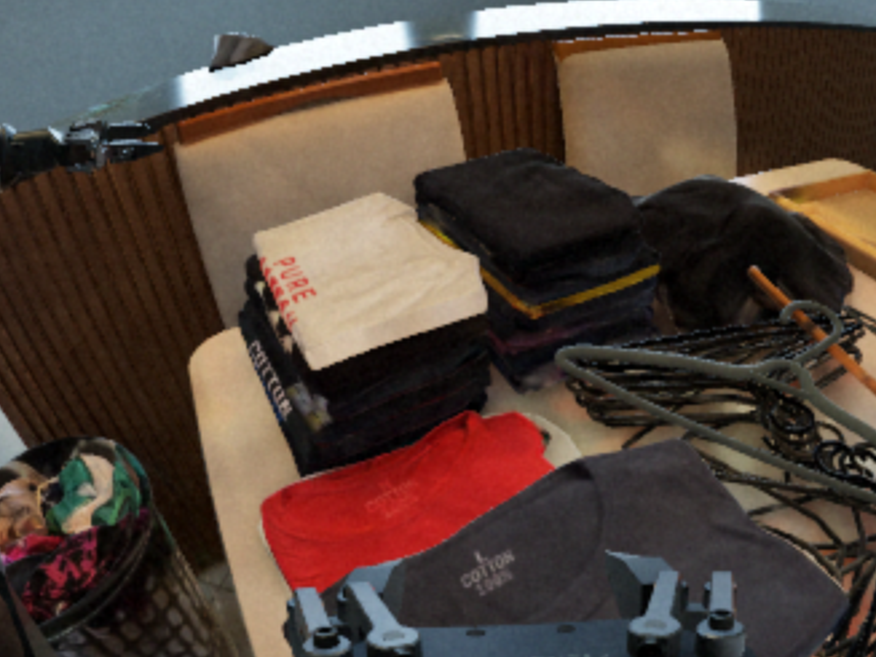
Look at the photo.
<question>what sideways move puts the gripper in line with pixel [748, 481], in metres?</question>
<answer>right by 0.231</answer>
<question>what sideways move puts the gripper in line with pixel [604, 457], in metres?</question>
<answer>right by 0.076</answer>
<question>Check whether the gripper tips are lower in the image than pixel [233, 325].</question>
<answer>yep</answer>
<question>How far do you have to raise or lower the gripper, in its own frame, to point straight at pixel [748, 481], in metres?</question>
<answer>down by 0.029</answer>
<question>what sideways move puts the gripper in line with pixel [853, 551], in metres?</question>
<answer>right by 0.318</answer>
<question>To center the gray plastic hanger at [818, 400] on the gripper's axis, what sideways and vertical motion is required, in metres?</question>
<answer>right by 0.303, then up by 0.043</answer>
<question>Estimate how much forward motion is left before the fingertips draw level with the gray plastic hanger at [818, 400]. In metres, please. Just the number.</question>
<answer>0.303</answer>
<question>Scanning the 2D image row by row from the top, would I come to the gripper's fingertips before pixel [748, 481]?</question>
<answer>nope</answer>
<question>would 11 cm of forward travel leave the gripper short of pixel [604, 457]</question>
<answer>yep</answer>
